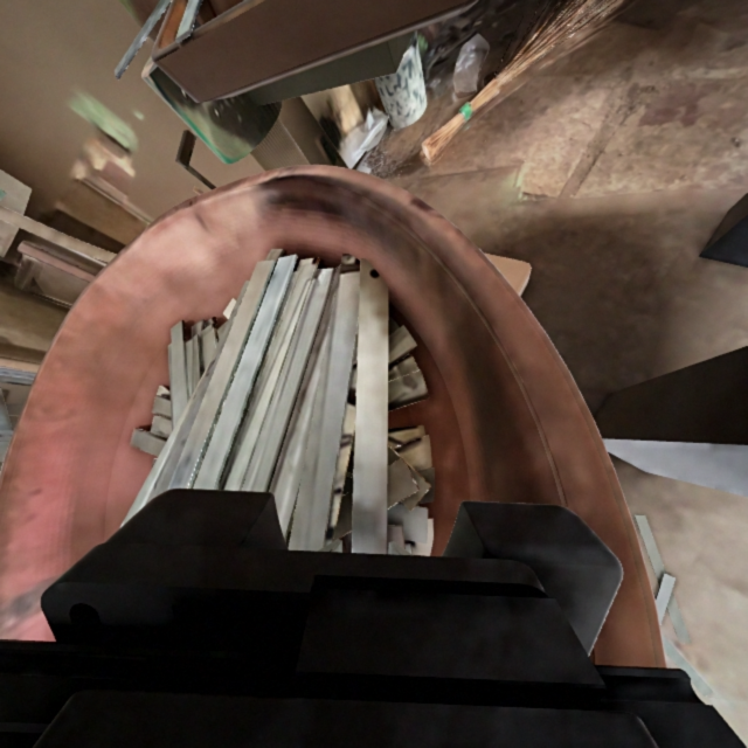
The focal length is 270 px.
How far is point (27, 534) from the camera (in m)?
0.24
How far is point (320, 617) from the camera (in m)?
0.03
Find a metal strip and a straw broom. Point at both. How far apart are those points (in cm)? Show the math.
Metal strip: pixel (365, 511), depth ≈ 15.2 cm
Straw broom: pixel (433, 151), depth ≈ 103.4 cm
Difference across the image ≈ 96.9 cm
Depth difference = 103.4 - 15.2 = 88.2 cm
Distance = sqrt(difference across the image^2 + depth difference^2) = sqrt(96.9^2 + 88.2^2) = 131.0 cm
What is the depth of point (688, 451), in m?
0.35
